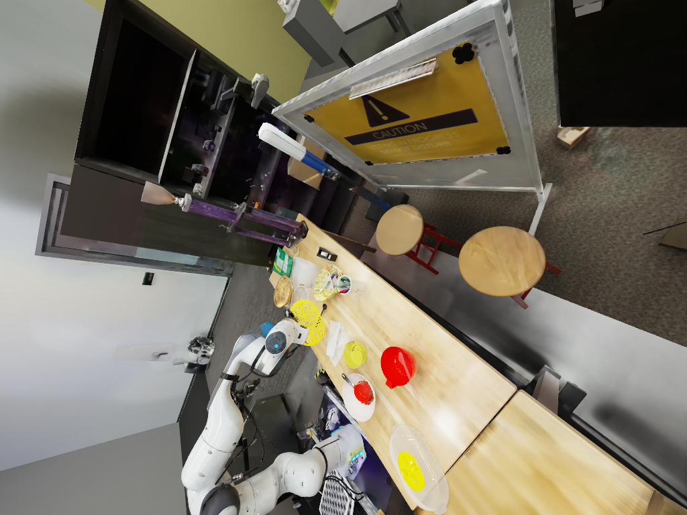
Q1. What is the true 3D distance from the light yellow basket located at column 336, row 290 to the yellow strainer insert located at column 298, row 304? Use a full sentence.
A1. The light yellow basket located at column 336, row 290 and the yellow strainer insert located at column 298, row 304 are 0.212 m apart.

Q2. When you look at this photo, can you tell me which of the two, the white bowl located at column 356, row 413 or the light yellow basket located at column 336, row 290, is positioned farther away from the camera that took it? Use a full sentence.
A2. Out of the white bowl located at column 356, row 413 and the light yellow basket located at column 336, row 290, the one further from the camera is the light yellow basket.

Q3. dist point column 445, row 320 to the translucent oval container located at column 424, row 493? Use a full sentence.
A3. Point column 445, row 320 and the translucent oval container located at column 424, row 493 sit about 1.133 m from each other.

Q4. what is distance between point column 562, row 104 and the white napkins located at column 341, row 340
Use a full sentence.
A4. Measured in 3D, the distance from point column 562, row 104 to the white napkins located at column 341, row 340 is 1.274 m.

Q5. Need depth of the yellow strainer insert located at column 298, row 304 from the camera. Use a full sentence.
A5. Relative to the camera, the yellow strainer insert located at column 298, row 304 sits at a depth of 1.098 m.

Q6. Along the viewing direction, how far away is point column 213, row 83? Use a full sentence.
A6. From where the picture was taken, point column 213, row 83 is about 1.520 m away.

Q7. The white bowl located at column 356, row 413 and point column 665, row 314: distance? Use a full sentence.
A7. The actual distance between the white bowl located at column 356, row 413 and point column 665, row 314 is close to 1.506 m.

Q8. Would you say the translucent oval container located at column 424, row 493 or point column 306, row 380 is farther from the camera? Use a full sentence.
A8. Of the translucent oval container located at column 424, row 493 and point column 306, row 380, the more distant from the viewpoint is point column 306, row 380.

